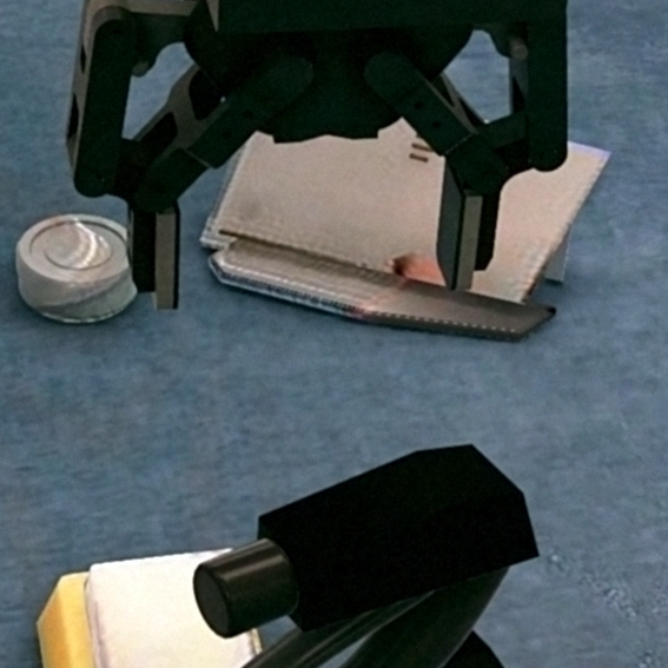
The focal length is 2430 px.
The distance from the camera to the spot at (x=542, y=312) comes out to 106 cm.
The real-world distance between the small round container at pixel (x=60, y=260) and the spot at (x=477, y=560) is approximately 59 cm.
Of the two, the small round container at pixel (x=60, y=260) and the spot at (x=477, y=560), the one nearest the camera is the spot at (x=477, y=560).
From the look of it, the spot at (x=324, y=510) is 45 cm from the camera.
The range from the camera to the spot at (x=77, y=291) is 103 cm.
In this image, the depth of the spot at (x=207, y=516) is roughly 95 cm.
